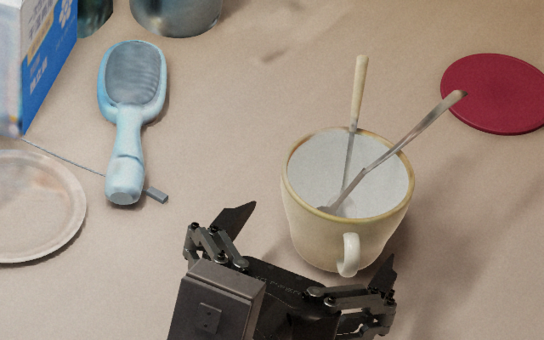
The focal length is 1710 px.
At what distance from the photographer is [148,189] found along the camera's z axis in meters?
1.242

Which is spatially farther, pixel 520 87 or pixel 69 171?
pixel 520 87

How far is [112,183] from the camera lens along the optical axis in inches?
48.16

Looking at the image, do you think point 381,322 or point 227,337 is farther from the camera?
point 381,322

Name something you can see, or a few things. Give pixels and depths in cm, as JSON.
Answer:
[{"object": "spoon", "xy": [433, 116], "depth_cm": 120.3}, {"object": "small grey plug", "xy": [161, 198], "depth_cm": 123.7}, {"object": "light blue hairbrush", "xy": [142, 72], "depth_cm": 130.3}]

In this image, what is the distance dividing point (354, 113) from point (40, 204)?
233 mm

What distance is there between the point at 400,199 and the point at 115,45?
0.277m

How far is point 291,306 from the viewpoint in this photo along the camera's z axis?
1.078 m

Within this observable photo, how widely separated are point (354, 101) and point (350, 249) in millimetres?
115

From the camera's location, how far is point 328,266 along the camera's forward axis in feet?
3.932

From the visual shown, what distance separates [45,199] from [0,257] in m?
0.068

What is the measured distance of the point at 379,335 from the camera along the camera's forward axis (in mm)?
1116

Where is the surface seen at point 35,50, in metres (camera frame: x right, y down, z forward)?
(-0.172, -0.087, 1.247)

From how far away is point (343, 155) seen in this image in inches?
48.24

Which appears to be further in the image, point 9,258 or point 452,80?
point 452,80

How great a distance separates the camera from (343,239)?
115.3 centimetres

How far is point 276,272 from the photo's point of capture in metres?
1.109

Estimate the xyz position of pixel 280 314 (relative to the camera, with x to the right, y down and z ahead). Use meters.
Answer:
(0.005, 0.089, 1.058)
